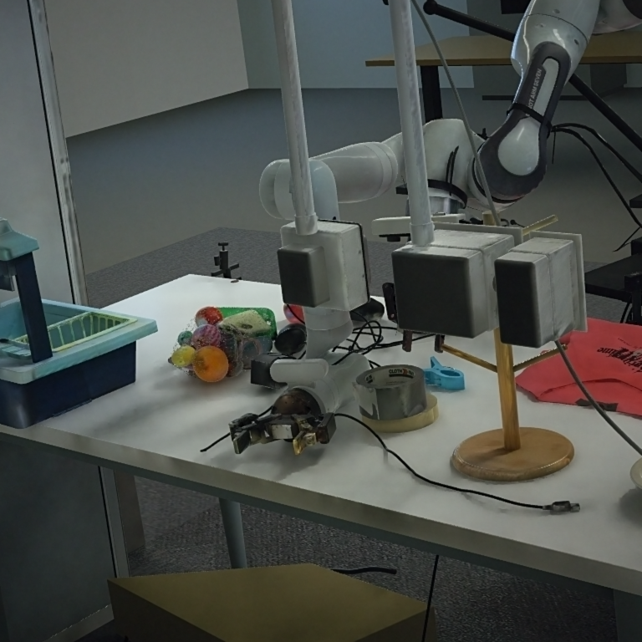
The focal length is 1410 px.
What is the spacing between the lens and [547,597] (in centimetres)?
303.5

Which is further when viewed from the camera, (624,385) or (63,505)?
(63,505)

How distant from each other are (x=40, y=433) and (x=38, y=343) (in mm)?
152

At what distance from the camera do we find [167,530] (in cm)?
359.1

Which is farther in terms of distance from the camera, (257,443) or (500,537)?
(257,443)

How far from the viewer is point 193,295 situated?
115.52 inches

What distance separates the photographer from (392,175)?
2.30 m

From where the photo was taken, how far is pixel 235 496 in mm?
2090

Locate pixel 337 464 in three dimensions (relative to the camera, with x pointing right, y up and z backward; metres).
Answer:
(0.023, -0.203, -1.992)

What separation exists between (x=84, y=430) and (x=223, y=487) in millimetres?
323

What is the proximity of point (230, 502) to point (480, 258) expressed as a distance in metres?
1.67

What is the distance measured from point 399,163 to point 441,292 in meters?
0.87

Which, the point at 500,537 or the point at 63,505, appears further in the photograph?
the point at 63,505

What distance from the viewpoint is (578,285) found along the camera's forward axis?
5.229 ft

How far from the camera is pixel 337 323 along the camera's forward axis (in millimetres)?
2188

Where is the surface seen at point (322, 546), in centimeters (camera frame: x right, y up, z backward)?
(0.3, -54.4, -339.9)

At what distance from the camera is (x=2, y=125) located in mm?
2740

